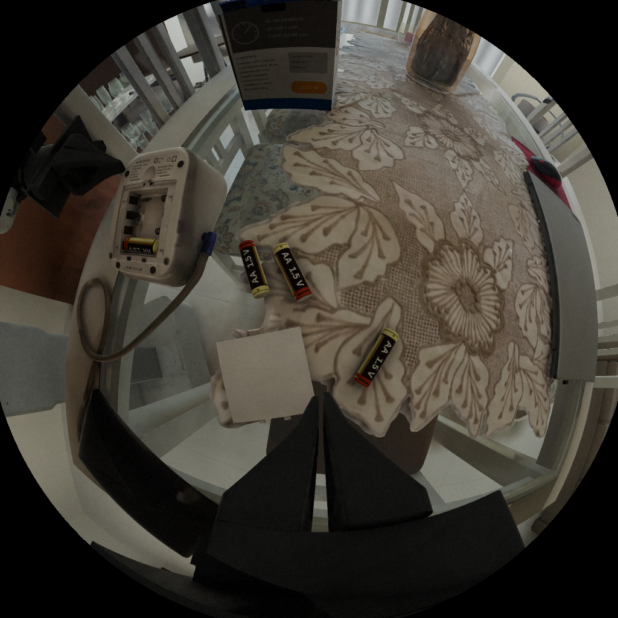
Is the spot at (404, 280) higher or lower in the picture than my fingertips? higher
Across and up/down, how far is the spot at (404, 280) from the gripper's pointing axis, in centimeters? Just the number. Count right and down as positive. [+7.5, -4.3]
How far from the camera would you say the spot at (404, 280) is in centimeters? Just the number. 18.4
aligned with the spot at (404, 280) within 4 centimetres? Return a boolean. false
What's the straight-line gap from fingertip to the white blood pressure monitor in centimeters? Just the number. 16.6
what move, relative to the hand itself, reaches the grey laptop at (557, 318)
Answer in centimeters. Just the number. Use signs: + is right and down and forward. [+34.1, -1.2, +8.3]
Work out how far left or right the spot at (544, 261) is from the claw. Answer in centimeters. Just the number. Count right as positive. +34.4
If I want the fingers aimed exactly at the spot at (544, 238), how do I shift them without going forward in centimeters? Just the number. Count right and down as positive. [+35.7, -11.9]
